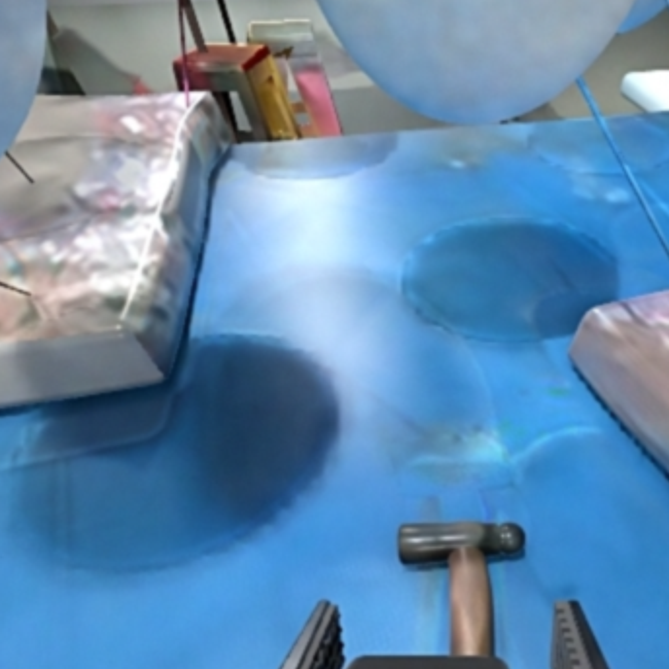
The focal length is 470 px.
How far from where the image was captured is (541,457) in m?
0.296

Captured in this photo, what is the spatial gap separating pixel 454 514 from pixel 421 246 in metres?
0.340

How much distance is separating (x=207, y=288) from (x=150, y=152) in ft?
0.629

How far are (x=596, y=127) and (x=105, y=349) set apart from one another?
73.8cm

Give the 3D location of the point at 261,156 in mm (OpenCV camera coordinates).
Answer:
(-70, -211, 794)

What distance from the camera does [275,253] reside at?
22.76 inches

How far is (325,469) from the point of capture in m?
0.331

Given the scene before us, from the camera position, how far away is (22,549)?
33.0 centimetres

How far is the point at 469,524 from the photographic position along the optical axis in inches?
9.61

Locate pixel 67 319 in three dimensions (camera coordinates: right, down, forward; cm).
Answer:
(-17.6, 0.8, 42.4)

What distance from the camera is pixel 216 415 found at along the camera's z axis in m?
0.397

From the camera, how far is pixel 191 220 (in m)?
0.596

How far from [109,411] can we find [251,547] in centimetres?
18.2

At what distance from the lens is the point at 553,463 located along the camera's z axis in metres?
0.290

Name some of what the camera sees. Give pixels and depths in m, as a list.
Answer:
- hammer [461,559]: 0.229 m
